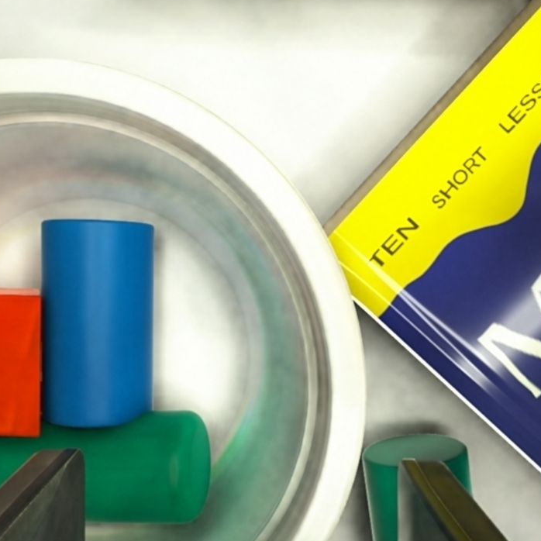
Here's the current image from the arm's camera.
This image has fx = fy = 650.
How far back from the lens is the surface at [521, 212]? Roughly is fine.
17 centimeters
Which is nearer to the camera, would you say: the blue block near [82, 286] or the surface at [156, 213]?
the blue block near [82, 286]
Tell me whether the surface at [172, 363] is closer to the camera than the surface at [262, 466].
no
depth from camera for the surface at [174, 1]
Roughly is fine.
21 centimeters
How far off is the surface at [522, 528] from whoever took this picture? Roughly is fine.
21 centimeters
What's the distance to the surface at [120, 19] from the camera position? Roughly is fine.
21 centimeters
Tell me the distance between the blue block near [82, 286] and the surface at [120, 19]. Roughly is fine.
9 centimeters
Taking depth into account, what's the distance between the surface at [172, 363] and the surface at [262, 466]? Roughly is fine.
5 centimeters
